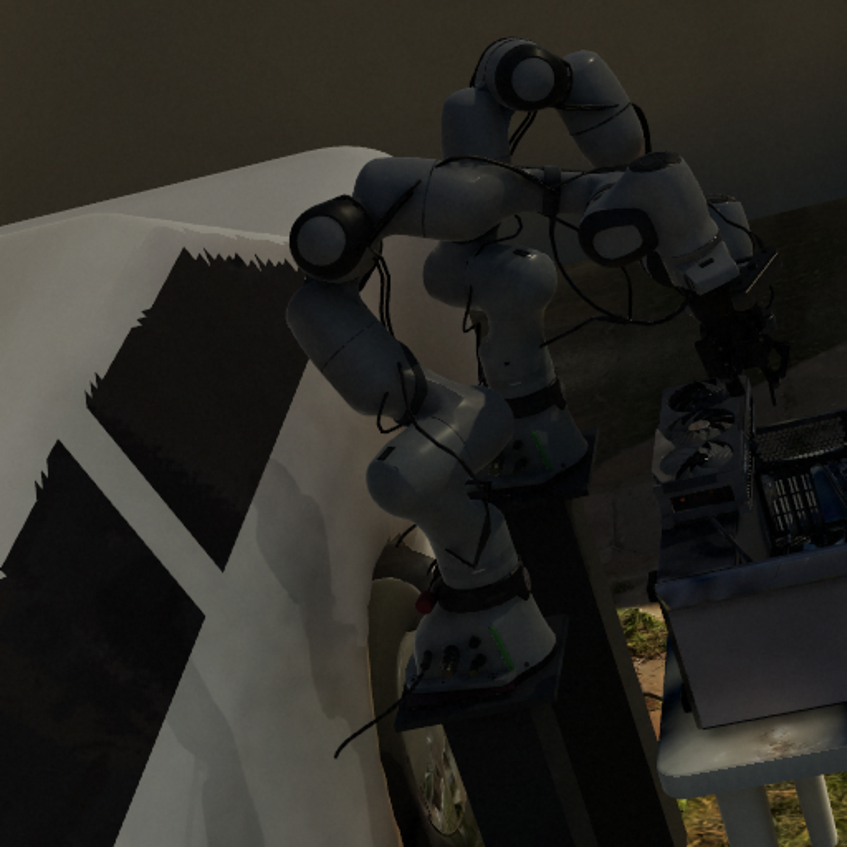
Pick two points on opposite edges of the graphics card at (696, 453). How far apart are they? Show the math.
Actual span ≈ 13.9 cm
Edge pixels: (653, 453), (750, 453)
Span in the image = 750 - 653 = 97 px
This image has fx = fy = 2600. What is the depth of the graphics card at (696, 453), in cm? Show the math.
Depth = focal length · actual span / span in the image = 2600 · 13.9 / 97 = 372.6 cm
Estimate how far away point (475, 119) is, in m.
4.08
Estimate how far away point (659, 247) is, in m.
3.54
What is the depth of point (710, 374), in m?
3.58
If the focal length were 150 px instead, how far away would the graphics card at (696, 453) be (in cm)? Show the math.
Depth = focal length · actual span / span in the image = 150 · 13.9 / 97 = 21.5 cm
